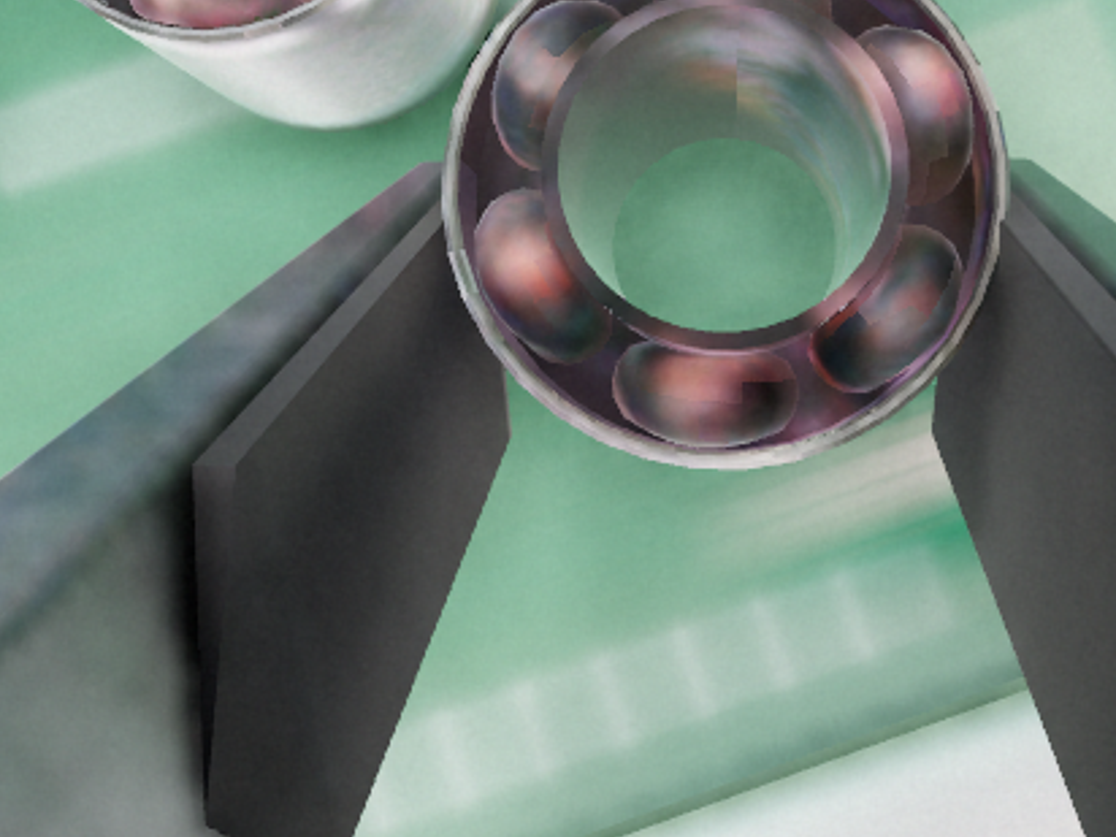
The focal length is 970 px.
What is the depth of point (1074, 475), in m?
0.059
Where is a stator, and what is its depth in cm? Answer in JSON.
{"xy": [529, 112], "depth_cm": 7.7}
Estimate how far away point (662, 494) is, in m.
0.124
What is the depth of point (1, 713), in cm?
3.3
